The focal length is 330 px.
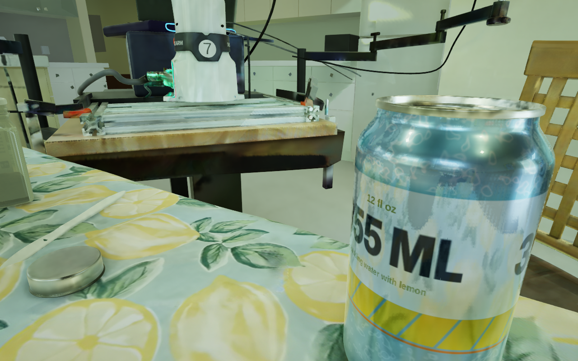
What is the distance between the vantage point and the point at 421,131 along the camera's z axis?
0.337 feet

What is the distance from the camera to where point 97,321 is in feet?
0.600

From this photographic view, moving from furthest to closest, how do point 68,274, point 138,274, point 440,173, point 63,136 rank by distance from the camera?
1. point 63,136
2. point 138,274
3. point 68,274
4. point 440,173

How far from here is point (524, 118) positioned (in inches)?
3.78

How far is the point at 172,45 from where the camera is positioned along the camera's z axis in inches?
35.12

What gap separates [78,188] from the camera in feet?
1.233

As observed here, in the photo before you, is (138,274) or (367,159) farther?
(138,274)

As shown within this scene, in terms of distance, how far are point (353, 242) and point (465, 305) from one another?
4.4 cm

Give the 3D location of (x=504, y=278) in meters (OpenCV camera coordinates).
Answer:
(0.070, 0.032, 0.107)

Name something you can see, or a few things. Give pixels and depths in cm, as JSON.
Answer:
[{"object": "soda can", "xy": [463, 173], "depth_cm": 9.5}, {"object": "white knife", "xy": [37, 245], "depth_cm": 25.5}, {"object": "metal jar lid", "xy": [43, 278], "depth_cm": 19.9}]

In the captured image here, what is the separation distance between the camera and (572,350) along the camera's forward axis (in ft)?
0.540

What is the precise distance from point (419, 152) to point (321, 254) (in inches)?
6.27

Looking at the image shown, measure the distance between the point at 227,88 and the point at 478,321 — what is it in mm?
718

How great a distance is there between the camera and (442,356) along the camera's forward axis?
117 millimetres

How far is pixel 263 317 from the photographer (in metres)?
0.184

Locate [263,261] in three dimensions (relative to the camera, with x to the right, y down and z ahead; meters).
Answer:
(-0.018, 0.058, 0.239)

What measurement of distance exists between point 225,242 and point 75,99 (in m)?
0.783

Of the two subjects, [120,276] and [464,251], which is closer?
[464,251]
